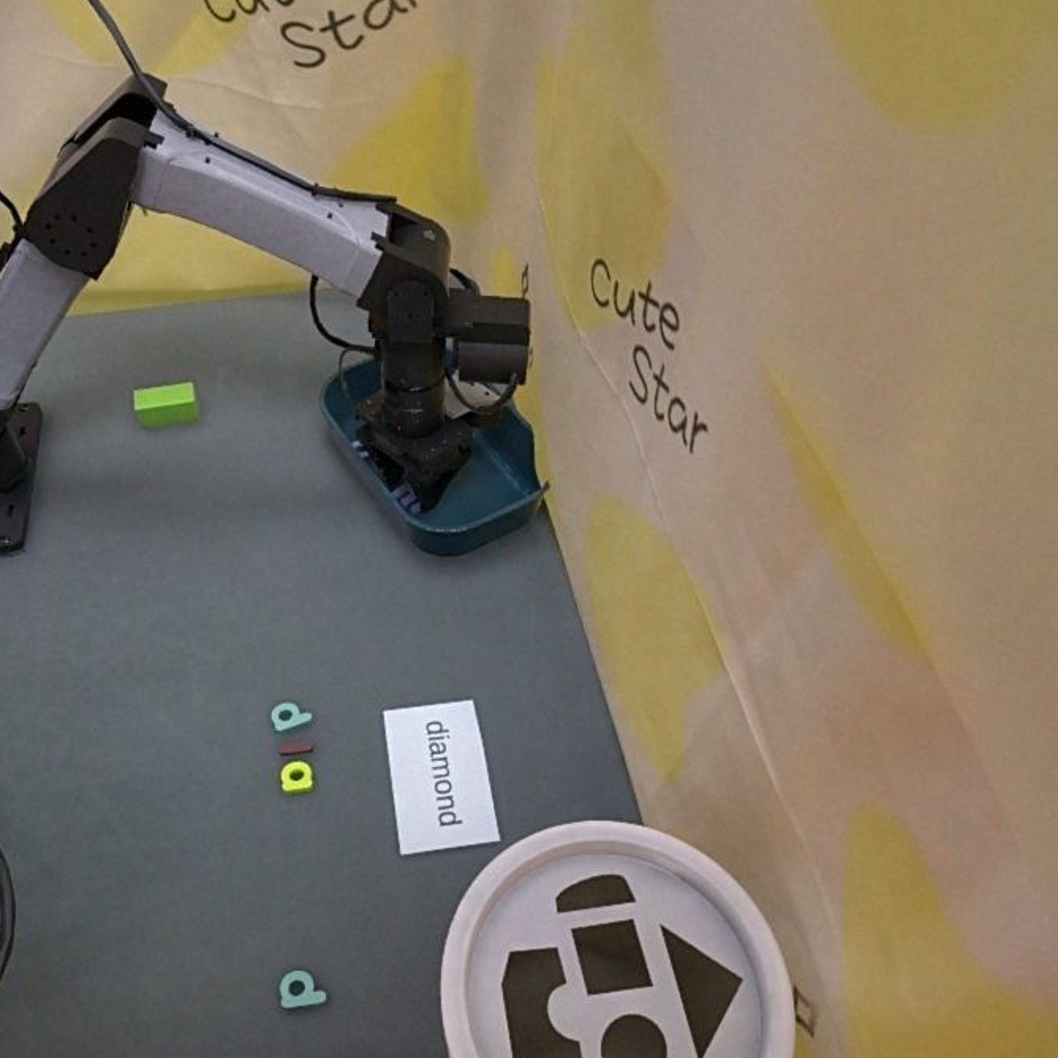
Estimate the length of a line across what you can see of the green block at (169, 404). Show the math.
True span ≈ 6.6 cm
Endpoints: (134, 410), (197, 401)
Apparent span = √((197 - 134)² + (410 - 401)²) = 64 px
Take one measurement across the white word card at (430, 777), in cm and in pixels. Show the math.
True span ≈ 8.0 cm
Endpoints: (392, 782), (486, 771)
Apparent span = √((486 - 392)² + (782 - 771)²) = 95 px
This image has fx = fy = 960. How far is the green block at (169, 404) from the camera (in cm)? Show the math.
Depth = focal length · true span / apparent span = 960 · 6.6 / 64 = 99.0 cm
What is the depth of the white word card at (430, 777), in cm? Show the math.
Depth = focal length · true span / apparent span = 960 · 8.0 / 95 = 80.8 cm
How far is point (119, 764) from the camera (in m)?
0.806
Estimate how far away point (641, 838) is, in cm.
53.6
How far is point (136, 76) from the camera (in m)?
0.658
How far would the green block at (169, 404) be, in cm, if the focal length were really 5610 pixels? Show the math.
Depth = focal length · true span / apparent span = 5610 · 6.6 / 64 = 578.5 cm
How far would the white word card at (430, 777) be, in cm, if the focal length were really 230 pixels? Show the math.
Depth = focal length · true span / apparent span = 230 · 8.0 / 95 = 19.4 cm
